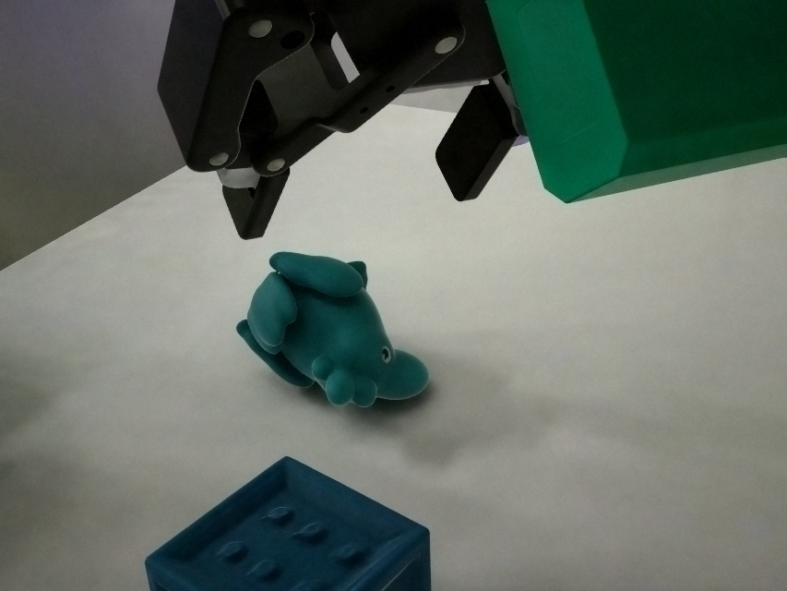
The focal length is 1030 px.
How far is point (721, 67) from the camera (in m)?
0.16
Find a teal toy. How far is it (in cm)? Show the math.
Pixel: (302, 310)
Endpoints: (257, 288), (428, 373)
Apparent size = sqrt((428 - 257)^2 + (373 - 288)^2) = 191 px
Real size: about 7.6 cm
Depth = focal length * real size / apparent size = 1030 * 7.6 / 191 = 41.0 cm
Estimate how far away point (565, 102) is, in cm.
15.5
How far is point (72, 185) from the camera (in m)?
0.94
